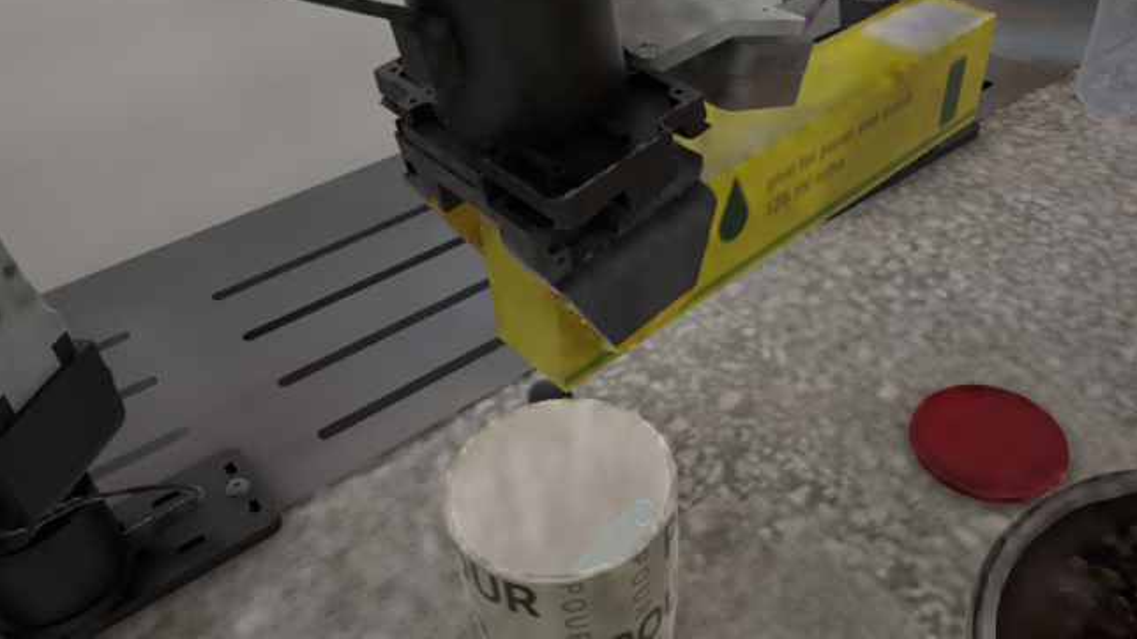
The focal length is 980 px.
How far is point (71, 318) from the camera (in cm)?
68.1
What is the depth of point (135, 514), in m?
0.527
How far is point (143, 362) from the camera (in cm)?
64.2
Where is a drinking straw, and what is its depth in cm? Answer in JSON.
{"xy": [636, 514], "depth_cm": 33.2}
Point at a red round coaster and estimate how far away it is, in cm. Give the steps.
Location: (959, 433)
Endpoints: (909, 443), (1068, 443)
Apparent size = 1068 - 909 = 159 px
Real size ~ 8.8 cm
Distance = focal length * real size / apparent size = 980 * 8.8 / 159 = 54.2 cm
